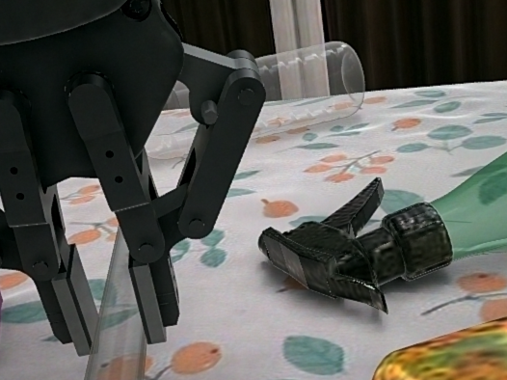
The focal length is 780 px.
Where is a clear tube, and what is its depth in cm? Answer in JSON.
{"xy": [114, 360], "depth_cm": 25.4}
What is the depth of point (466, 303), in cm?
32.0
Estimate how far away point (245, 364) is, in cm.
30.4
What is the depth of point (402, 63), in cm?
94.7
